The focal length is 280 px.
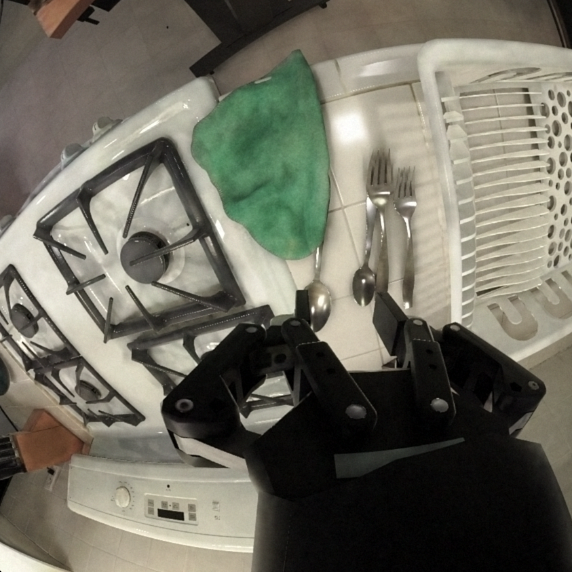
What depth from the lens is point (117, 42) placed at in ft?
2.480

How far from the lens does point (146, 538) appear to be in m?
0.411

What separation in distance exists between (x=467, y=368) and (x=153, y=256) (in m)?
0.311

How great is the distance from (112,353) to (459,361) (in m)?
0.517

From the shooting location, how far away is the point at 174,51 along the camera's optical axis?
32.27 inches

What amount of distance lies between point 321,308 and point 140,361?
298mm

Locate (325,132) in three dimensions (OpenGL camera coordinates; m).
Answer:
(0.037, 0.146, -0.237)

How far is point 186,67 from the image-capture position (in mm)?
866

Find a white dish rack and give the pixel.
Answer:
[441, 58]

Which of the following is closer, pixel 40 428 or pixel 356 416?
pixel 356 416

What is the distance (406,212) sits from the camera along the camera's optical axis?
281mm

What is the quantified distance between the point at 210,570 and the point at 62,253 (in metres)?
0.641

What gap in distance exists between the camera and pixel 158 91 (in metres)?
0.915

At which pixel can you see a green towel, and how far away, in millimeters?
(247,147), 252 millimeters

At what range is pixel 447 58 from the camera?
116mm

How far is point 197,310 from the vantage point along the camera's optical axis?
1.200 feet

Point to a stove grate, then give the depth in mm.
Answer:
(166, 151), 252 mm

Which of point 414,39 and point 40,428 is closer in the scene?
point 40,428

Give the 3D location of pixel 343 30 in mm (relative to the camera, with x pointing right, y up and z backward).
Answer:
(230, 1033, -778)

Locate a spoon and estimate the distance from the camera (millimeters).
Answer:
(368,286), 330 millimeters

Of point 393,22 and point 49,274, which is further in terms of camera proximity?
point 393,22
